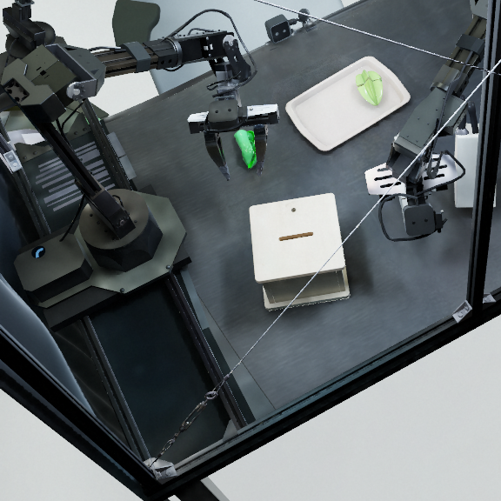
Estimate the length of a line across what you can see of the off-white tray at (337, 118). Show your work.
Physical span: about 22.7 cm
Edges: (300, 131), (394, 74)
Apparent span = sqrt((394 - 300)^2 + (131 - 74)^2) = 110 px
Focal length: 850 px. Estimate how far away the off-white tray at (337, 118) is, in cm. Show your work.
Depth = focal length * physical span / apparent span = 850 * 22.7 / 110 = 175.4 cm
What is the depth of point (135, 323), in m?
1.516
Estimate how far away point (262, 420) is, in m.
1.384
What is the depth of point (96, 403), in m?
1.627
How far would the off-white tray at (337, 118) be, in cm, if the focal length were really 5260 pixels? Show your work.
Depth = focal length * physical span / apparent span = 5260 * 22.7 / 110 = 1085.5 cm
